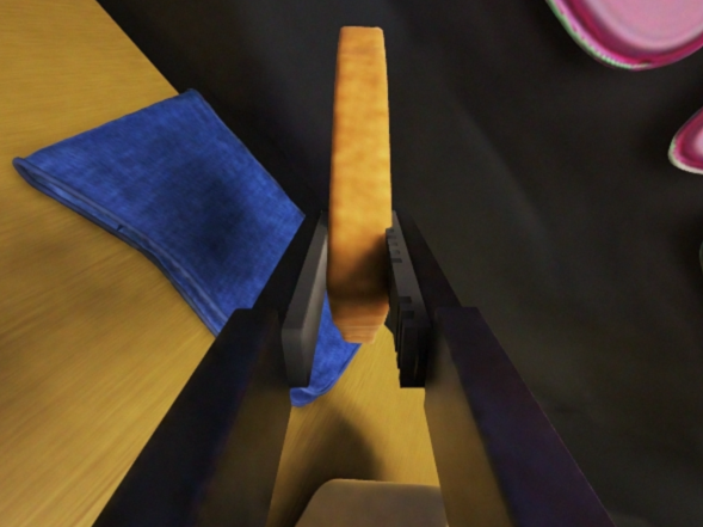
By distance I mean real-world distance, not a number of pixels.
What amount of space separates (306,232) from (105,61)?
0.443m

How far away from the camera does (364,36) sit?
111 millimetres

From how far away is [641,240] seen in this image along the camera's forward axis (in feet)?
0.693

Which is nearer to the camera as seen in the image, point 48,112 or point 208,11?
point 48,112

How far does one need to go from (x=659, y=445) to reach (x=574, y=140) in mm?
437

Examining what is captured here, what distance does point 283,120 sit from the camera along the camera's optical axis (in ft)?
1.379

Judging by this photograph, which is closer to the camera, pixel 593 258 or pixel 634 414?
pixel 593 258

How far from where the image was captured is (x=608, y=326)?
28.4 cm

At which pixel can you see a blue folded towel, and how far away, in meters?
(162, 210), 0.304 meters

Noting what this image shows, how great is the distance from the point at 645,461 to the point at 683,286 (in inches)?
15.30

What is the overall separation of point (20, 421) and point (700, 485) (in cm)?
71.6

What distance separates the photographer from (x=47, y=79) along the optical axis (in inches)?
12.25

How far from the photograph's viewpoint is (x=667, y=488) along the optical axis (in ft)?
1.462

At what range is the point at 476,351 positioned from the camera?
35 millimetres

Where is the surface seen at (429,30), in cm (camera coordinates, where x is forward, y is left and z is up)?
(18.7, -4.6, 13.8)

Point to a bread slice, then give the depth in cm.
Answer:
(364, 271), 7.5 cm

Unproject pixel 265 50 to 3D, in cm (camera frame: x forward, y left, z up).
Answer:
(34.8, 9.3, 23.1)

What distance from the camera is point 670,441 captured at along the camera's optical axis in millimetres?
374
